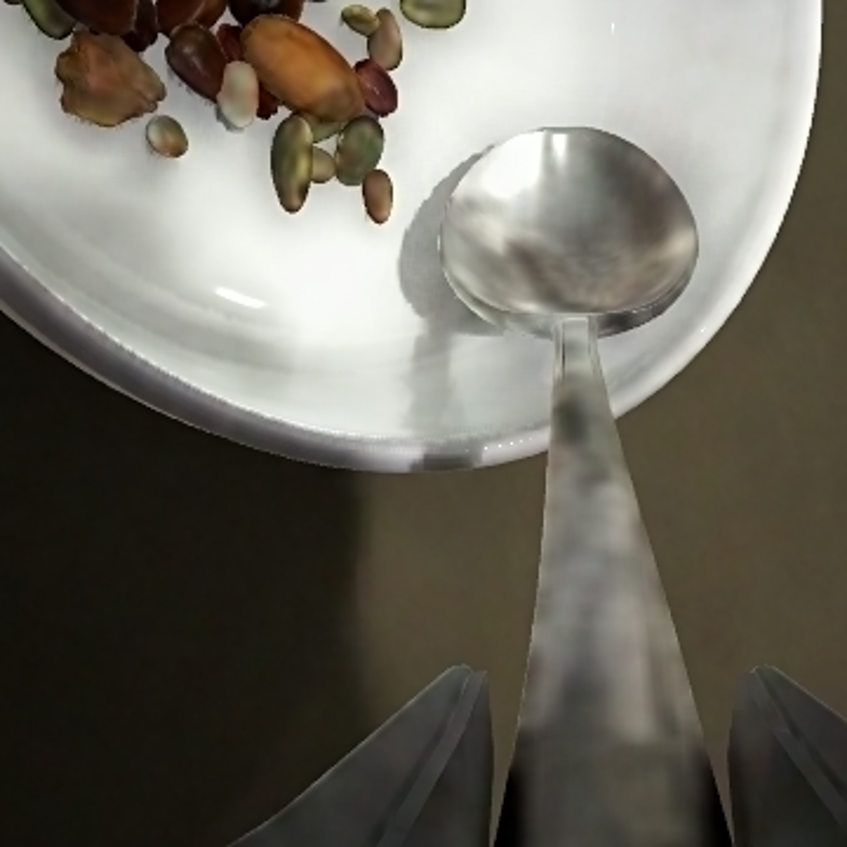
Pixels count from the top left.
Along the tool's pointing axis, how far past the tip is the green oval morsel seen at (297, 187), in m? Looks like 0.13 m.
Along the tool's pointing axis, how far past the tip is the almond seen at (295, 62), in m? Looks like 0.14 m.
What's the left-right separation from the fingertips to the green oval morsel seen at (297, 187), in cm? For the green oval morsel seen at (297, 187): 5 cm to the left.
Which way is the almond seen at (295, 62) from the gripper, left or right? Confirmed: left.
